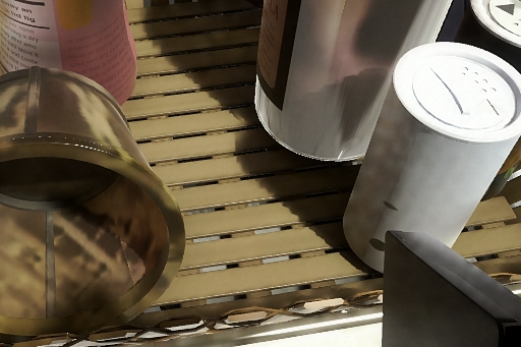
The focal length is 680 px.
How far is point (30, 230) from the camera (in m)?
0.264
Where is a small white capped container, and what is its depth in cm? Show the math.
Pixel: (433, 90)
Endpoints: (375, 124), (484, 193)
Size in pixels = sqrt((484 - 375)^2 + (193 - 124)^2) = 129 px
Actual size: about 4.0 cm
Depth = focal length * actual size / size in pixels = 680 * 4.0 / 129 = 21.1 cm
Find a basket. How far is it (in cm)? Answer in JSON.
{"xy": [236, 319], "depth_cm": 17.0}
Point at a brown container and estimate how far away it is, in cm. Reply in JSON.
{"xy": [50, 238], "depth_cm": 26.2}
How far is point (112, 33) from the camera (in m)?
0.284
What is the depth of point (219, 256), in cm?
26.9
